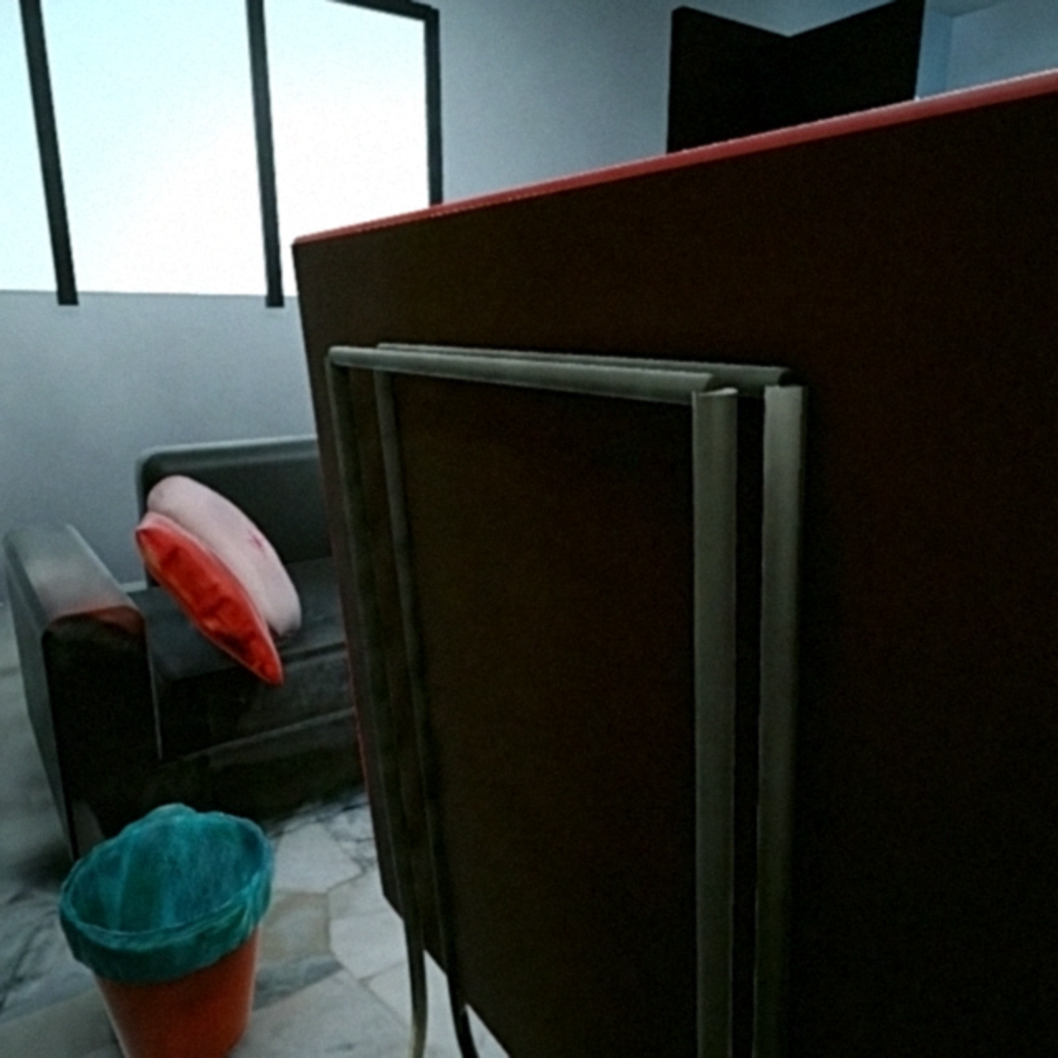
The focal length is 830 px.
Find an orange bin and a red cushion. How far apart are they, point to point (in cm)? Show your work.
Orange bin: at (171, 957), depth ≈ 104.9 cm
Red cushion: at (228, 612), depth ≈ 146.1 cm
Difference across the image ≈ 40.4 cm
Depth difference = 146.1 - 104.9 = 41.2 cm
Straight-line distance = √(difference across the image² + depth difference²) = √(40.4² + 41.2²) = 57.7 cm
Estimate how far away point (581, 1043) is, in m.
0.772
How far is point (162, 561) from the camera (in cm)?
137.4
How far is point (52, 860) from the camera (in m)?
1.652
